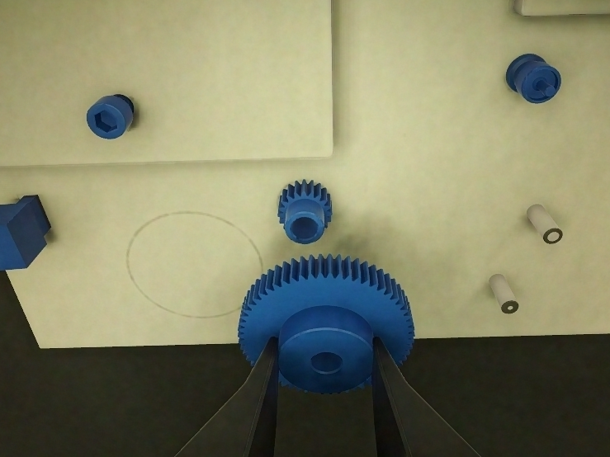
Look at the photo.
Sideways adjustment for the blue stepped cylinder at column 534, row 89? Tell me briefly.
Around 0.073m right.
Shift the hand to face the small blue fastener at column 115, row 109: how much over and up or down? Tell me briefly.
Move the gripper 0.069m left and 0.083m up.
how far in front of the tool tip is the blue stepped cylinder at column 534, row 89, along the approach
Tell me briefly.
Around 0.022m forward.
How close are the fingertips to the small blue gear, distance-wise? Tell me briefly.
Something like 0.056m.
